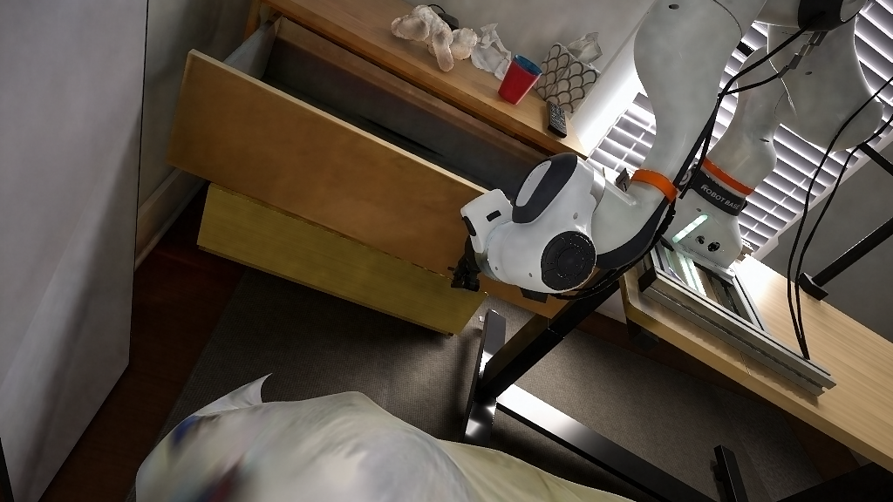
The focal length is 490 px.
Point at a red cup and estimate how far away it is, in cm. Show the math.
Pixel: (514, 88)
Edge pixels: (505, 100), (524, 70)
Size in pixels = sqrt((524 - 505)**2 + (100 - 70)**2) = 36 px
Actual size ~ 8.1 cm
Depth = focal length * actual size / size in pixels = 490 * 8.1 / 36 = 110.2 cm
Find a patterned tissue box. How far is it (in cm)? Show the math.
Pixel: (573, 73)
Edge pixels: (549, 52), (594, 82)
Size in pixels = sqrt((594 - 549)**2 + (82 - 52)**2) = 54 px
Actual size ~ 15.3 cm
Depth = focal length * actual size / size in pixels = 490 * 15.3 / 54 = 138.8 cm
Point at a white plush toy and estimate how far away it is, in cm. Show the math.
Pixel: (460, 39)
Edge pixels: (409, 14), (467, 57)
Size in pixels = sqrt((467 - 409)**2 + (57 - 14)**2) = 72 px
Actual size ~ 16.0 cm
Depth = focal length * actual size / size in pixels = 490 * 16.0 / 72 = 108.9 cm
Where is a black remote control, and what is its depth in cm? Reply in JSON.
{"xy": [559, 127], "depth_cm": 116.6}
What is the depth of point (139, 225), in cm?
115.3
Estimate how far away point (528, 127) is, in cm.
112.8
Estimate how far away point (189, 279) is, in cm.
129.2
